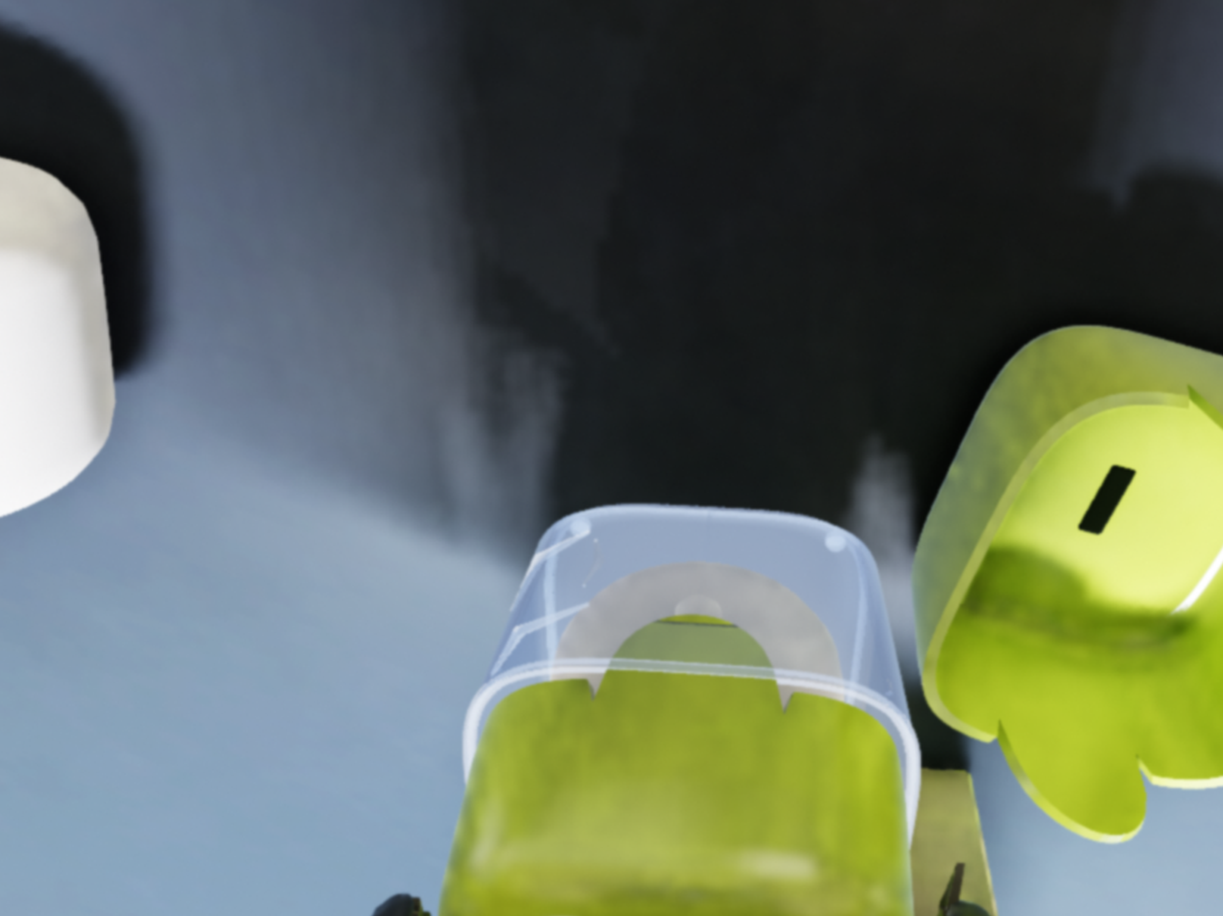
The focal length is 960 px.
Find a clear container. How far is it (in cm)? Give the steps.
Pixel: (794, 576)
Opposite edges: (503, 629), (902, 688)
Span in the image = sqrt((902 - 503)^2 + (688 - 629)^2) = 403 px
Actual span ≈ 4.1 cm
Distance from the camera = focal length * actual span / span in the image = 960 * 4.1 / 403 = 9.8 cm
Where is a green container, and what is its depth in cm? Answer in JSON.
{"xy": [1210, 592], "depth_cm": 11.7}
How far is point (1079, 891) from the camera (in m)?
0.148
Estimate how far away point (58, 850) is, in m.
0.159
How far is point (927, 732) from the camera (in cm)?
13.5
